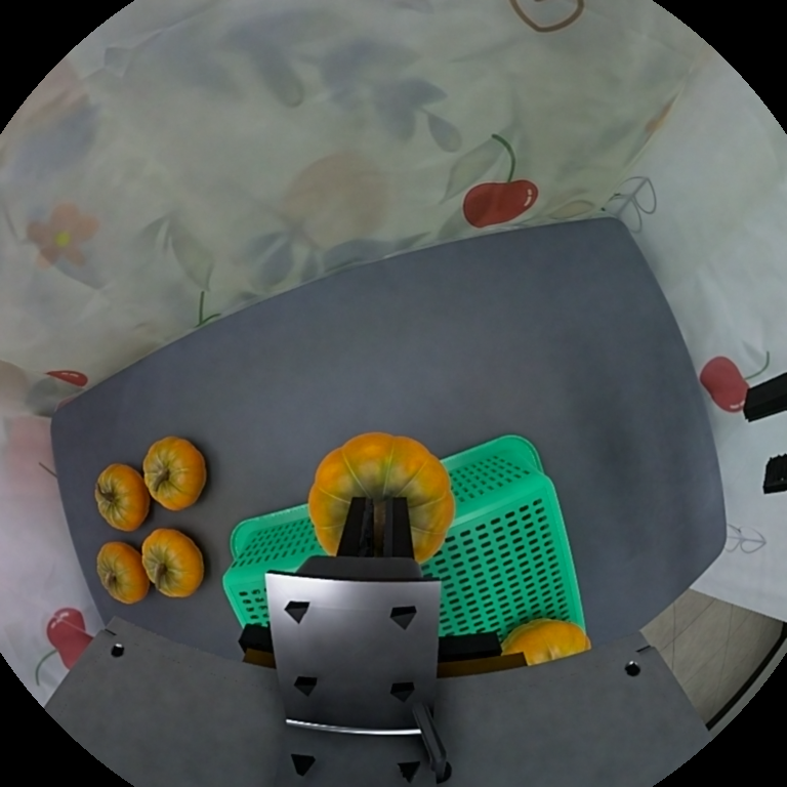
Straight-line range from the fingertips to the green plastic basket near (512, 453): 20.5 centimetres.
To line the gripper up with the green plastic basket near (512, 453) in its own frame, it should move 12.6 centimetres right and 3.6 centimetres down.
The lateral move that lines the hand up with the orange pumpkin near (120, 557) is 31.6 centimetres left.
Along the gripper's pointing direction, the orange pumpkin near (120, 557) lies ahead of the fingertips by 7.4 centimetres.
